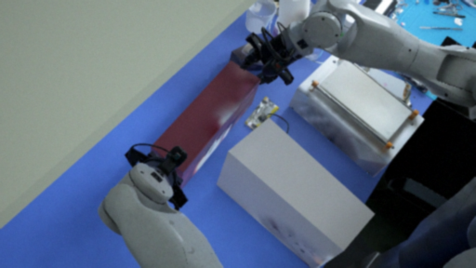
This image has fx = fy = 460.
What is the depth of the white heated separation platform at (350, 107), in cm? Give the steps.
Physical span ≈ 28.5 cm
Endpoints: (311, 73), (400, 149)
Span in the image = √((400 − 311)² + (149 − 73)²) = 117 px
Distance = focal length × physical span / span in the image = 460 × 28.5 / 117 = 112.1 cm
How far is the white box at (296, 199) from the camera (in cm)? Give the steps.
Physical span ≈ 29.1 cm
Endpoints: (236, 145), (347, 246)
Span in the image = √((347 − 236)² + (246 − 145)²) = 150 px
Distance = focal length × physical span / span in the image = 460 × 29.1 / 150 = 89.2 cm
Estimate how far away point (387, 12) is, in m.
1.397
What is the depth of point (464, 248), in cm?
65.4
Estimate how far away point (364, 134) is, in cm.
110.6
